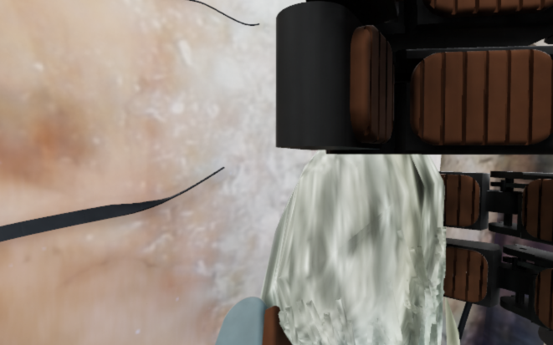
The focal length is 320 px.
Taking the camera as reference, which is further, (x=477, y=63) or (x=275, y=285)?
(x=275, y=285)

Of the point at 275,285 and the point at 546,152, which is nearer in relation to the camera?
the point at 546,152

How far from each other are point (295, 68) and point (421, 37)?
0.124ft

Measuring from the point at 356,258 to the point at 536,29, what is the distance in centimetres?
6.1

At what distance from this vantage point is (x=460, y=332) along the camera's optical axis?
0.11m

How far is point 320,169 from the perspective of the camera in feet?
0.33

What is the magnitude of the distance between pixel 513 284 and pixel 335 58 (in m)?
0.11

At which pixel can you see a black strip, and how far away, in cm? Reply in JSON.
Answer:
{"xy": [35, 227], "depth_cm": 21.4}

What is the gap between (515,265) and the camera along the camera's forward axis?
0.11m

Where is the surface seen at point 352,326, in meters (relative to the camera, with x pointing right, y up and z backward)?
(0.017, -0.035, -0.073)

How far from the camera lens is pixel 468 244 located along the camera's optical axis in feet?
0.39

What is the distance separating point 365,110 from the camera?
1.75 inches

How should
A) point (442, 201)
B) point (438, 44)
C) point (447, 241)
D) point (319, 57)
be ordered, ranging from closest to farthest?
1. point (319, 57)
2. point (438, 44)
3. point (442, 201)
4. point (447, 241)

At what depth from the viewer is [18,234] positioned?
21.0cm

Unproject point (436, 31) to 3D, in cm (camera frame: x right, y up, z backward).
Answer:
(3.2, 2.8, -6.2)

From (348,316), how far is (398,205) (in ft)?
0.10

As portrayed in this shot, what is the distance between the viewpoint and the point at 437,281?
0.09 meters

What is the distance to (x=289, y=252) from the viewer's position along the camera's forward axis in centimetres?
8.4
